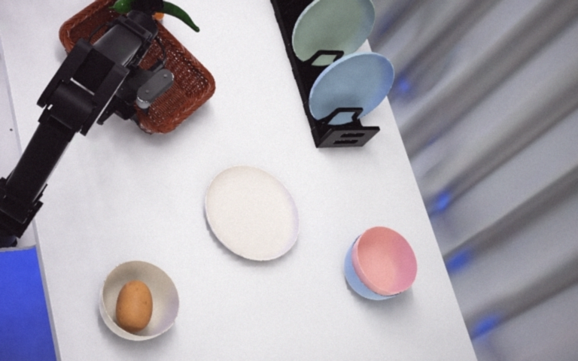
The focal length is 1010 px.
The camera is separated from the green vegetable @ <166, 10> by 6.5 feet.
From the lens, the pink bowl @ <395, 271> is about 6.7 feet away.
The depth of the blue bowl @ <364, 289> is 6.5 feet.
